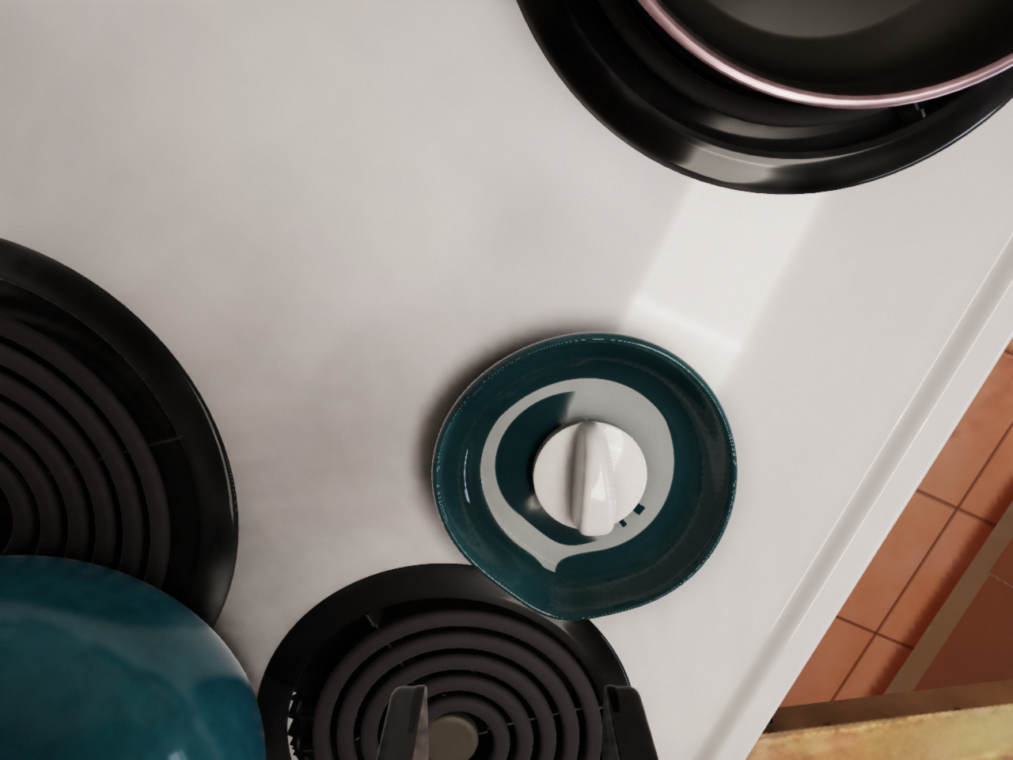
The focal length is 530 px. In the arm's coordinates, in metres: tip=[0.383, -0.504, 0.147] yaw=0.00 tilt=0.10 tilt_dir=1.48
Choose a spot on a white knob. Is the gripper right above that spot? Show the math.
White knob: pixel (573, 488)
Spot straight below the gripper: (508, 473)
Gap right in the picture ≈ 0.028 m
Gap up in the picture ≈ -0.002 m
Picture right, in the arm's axes = (cos(yaw), sin(yaw)) = (cos(0.00), sin(0.00)) = (1.000, 0.000)
Picture up, in the arm's axes = (-sin(yaw), cos(yaw)) = (0.000, 1.000)
Move = gap right * picture right + gap up * picture up = 0.028 * (1.000, 0.000) + (-0.002) * (0.000, 1.000) = (0.028, -0.002) m
New position = tip + move = (0.383, -0.504) + (0.028, -0.002) = (0.411, -0.506) m
Length of the move = sqrt(0.028^2 + (-0.002)^2) = 0.028 m
Lined up (within 0.02 m)? 0.028 >= 0.02, so no
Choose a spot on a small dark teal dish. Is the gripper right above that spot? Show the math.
Small dark teal dish: pixel (470, 447)
Spot straight below the gripper: (508, 473)
Gap right in the picture ≈ -0.017 m
Gap up in the picture ≈ 0.014 m
Picture right, in the arm's axes = (cos(yaw), sin(yaw)) = (cos(0.00), sin(0.00)) = (1.000, 0.000)
Picture up, in the arm's axes = (-sin(yaw), cos(yaw)) = (0.000, 1.000)
Move = gap right * picture right + gap up * picture up = -0.017 * (1.000, 0.000) + 0.014 * (0.000, 1.000) = (-0.017, 0.014) m
New position = tip + move = (0.383, -0.504) + (-0.017, 0.014) = (0.366, -0.490) m
Length of the move = sqrt((-0.017)^2 + 0.014^2) = 0.022 m
Lined up (within 0.02 m)? 0.022 >= 0.02, so no
